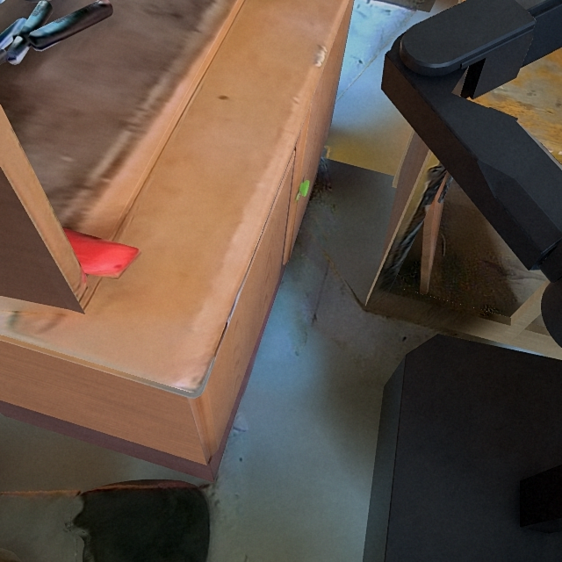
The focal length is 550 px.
the dark-handled utensil at column 77, row 24 → point column 15, row 321 length - 40cm
point column 477, row 367 depth (from camera) - 112cm
closest between the dark-handled utensil at column 77, row 24 and point column 522, row 379 - the dark-handled utensil at column 77, row 24
closest to lens, point column 106, row 171 or point column 445, row 359 - point column 106, row 171
point column 15, row 321 camera distance - 56cm
distance from camera to point column 71, row 198 - 60cm
range to point column 124, row 264 - 55cm
